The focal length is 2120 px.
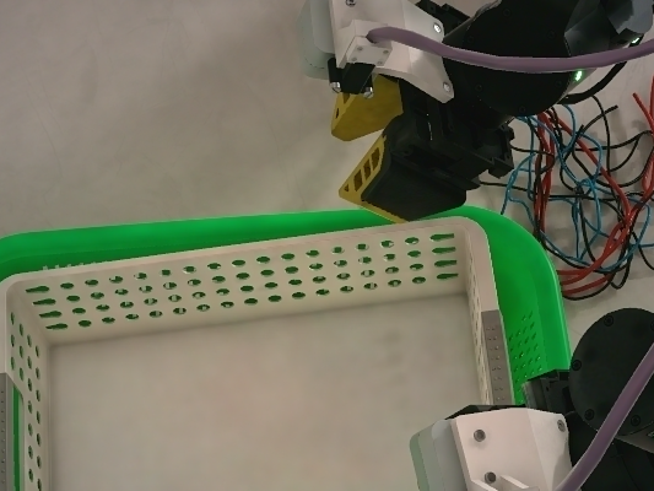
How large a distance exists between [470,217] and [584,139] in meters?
0.182

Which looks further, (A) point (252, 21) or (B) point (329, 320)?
(A) point (252, 21)

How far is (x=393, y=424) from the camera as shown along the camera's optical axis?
1.277m

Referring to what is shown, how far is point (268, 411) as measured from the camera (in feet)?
4.238

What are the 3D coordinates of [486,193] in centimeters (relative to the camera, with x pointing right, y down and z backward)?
(10.6, -3.5, -141.3)

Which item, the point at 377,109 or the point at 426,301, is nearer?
the point at 377,109

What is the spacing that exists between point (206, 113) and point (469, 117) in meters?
0.352

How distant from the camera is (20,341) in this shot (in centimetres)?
127.4

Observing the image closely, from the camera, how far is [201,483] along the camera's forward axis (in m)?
1.275

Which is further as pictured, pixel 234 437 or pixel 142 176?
pixel 142 176

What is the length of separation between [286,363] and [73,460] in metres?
0.143

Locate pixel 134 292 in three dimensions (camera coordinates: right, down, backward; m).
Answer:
(-0.117, 0.029, -1.285)

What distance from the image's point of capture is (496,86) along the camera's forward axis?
102.9 centimetres

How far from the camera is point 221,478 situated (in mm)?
1275

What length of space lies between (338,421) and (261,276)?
0.099 metres

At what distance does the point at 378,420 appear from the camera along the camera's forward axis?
128.0cm

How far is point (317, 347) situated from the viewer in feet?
4.291

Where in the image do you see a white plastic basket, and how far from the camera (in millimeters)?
(363, 363), 1299 millimeters
